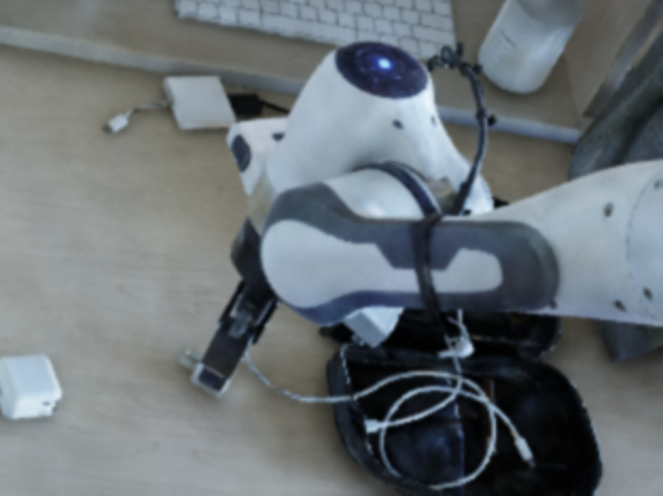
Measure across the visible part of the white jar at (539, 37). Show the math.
Actual size ~ 6.7 cm
Edge pixels: (497, 16), (563, 50)
Apparent size = sqrt((563 - 497)**2 + (50 - 16)**2) = 74 px
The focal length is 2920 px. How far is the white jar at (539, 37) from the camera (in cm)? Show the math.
Distance = focal length * actual size / apparent size = 2920 * 6.7 / 74 = 264.4 cm
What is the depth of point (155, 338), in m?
2.404
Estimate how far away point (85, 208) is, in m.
2.482
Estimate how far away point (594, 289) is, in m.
1.908
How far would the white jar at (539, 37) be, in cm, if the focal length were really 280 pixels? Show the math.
Distance = focal length * actual size / apparent size = 280 * 6.7 / 74 = 25.4 cm
